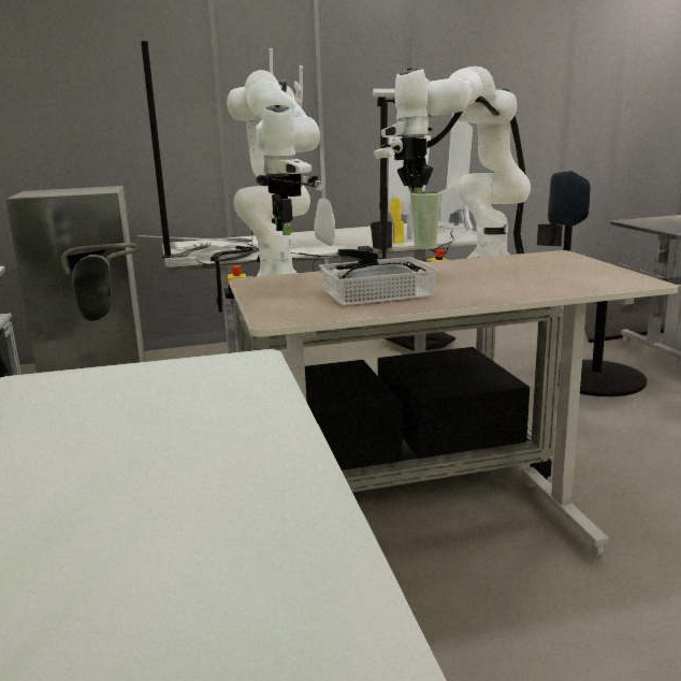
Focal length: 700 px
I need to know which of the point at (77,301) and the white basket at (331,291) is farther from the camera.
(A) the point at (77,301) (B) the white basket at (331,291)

(A)

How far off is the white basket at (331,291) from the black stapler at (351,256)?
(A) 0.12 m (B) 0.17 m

(A)

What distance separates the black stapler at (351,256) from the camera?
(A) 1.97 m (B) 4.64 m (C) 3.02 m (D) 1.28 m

(A)

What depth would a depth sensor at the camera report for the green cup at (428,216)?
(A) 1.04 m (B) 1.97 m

(B)

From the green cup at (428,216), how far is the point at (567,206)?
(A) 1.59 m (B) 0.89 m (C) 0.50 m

(A)

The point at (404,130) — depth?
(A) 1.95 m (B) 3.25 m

(A)

